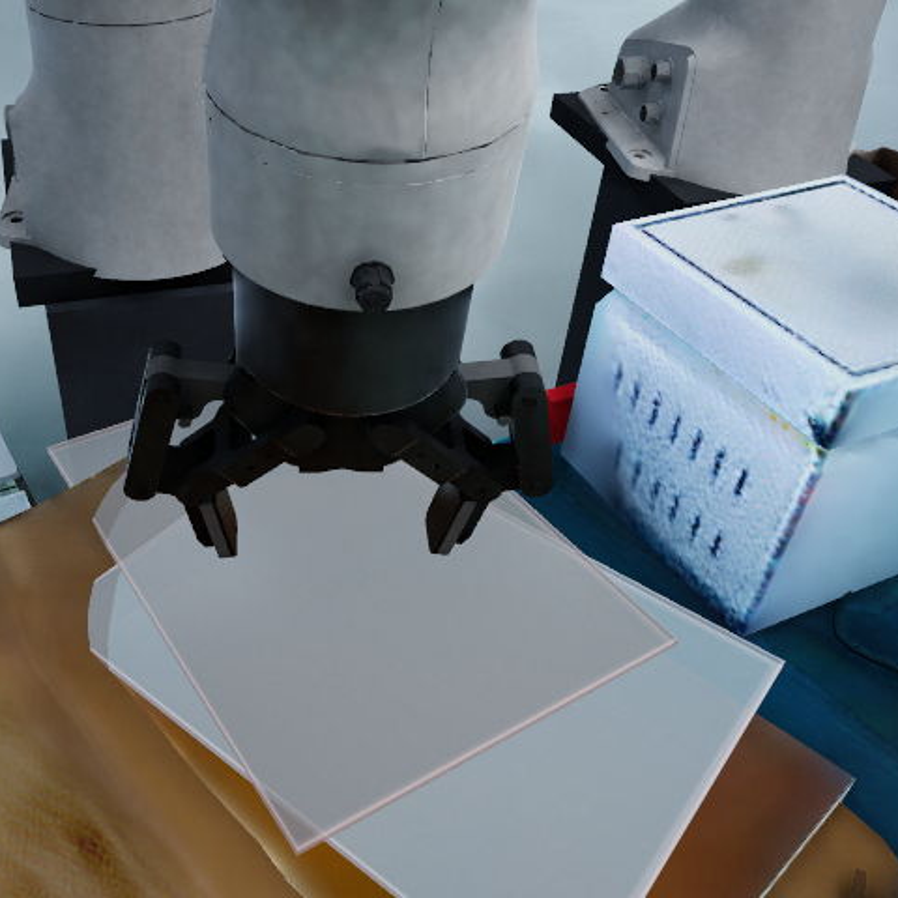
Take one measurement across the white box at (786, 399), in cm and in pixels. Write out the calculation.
Real size ≈ 18.6 cm
Opposite edges: (690, 587), (890, 198)
Size in the image = √((890 - 690)² + (587 - 198)²) = 437 px
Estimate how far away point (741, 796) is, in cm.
33.8
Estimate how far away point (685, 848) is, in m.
0.32
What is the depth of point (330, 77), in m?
0.23
